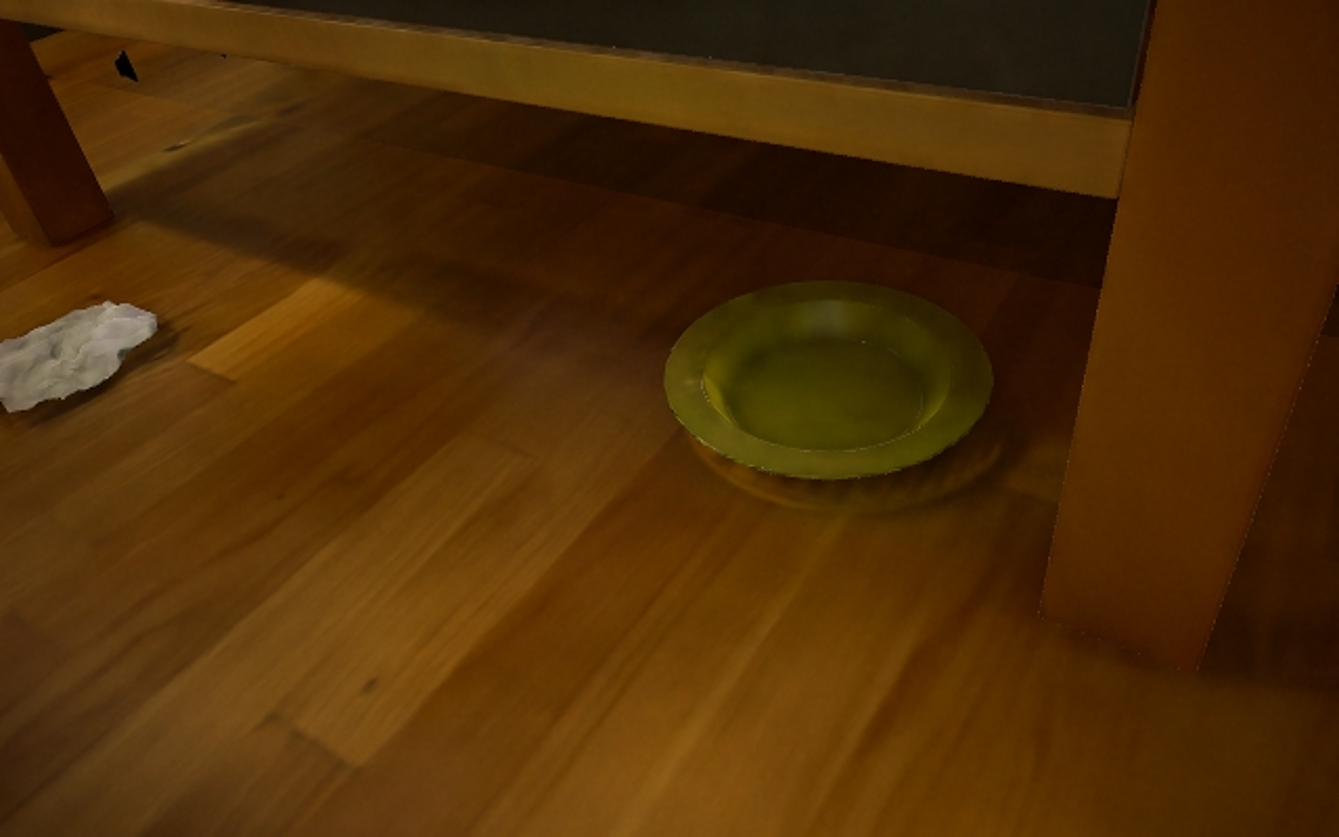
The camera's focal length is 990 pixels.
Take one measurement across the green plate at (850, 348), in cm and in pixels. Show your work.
Real size ≈ 17.8 cm
Opposite edges: (663, 379), (993, 379)
Size in the image = 993 − 663 = 330 px
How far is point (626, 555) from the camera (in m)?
0.488
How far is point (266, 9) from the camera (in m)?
0.498
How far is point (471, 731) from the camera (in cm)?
41.8
